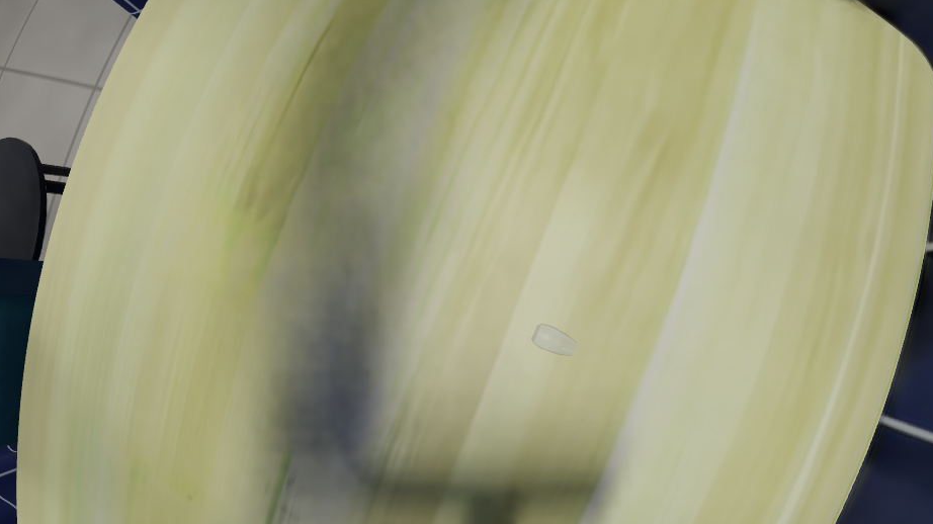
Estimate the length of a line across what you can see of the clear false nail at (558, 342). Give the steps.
Real span ~ 2.4 cm
Endpoints: (534, 331), (574, 350)
Span in the image = sqrt((574 - 534)**2 + (350 - 331)**2) = 44 px
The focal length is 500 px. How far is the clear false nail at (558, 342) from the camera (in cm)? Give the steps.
Depth = focal length * real span / span in the image = 500 * 2.4 / 44 = 27.3 cm
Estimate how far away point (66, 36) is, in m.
0.97
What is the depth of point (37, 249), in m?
0.56
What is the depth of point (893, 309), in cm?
26.9
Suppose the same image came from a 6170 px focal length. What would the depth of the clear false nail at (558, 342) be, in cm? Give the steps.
Depth = focal length * real span / span in the image = 6170 * 2.4 / 44 = 336.5 cm
